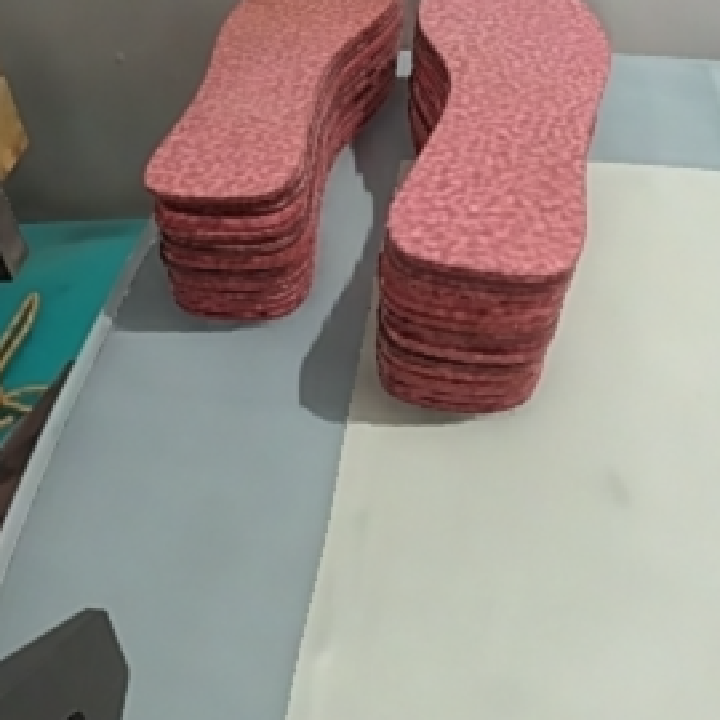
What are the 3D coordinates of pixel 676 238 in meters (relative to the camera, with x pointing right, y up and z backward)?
(0.135, 0.053, -0.314)

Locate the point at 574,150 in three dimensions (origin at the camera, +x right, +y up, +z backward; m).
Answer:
(0.074, 0.074, -0.260)

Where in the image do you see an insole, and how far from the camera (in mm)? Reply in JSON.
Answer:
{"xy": [545, 73], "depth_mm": 298}

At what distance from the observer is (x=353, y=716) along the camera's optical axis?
202 mm

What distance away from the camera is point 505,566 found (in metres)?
0.23

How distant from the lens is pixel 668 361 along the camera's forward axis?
0.885ft

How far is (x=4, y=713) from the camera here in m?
0.07

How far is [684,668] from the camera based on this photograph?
0.641 ft

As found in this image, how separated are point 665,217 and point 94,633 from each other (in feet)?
0.99

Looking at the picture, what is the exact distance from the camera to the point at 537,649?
207 mm

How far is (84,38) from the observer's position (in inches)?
19.40

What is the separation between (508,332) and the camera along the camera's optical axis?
0.764 feet
